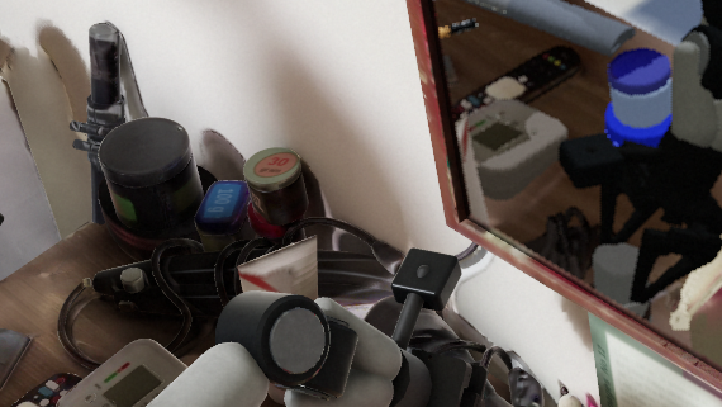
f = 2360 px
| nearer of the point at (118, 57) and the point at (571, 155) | The point at (571, 155). |
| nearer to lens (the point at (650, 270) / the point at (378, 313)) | The point at (650, 270). |
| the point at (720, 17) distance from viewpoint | 1.5 m. |
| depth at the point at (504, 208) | 1.9 m. |
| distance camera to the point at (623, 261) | 1.8 m. |
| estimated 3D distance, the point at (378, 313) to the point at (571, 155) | 0.4 m. |
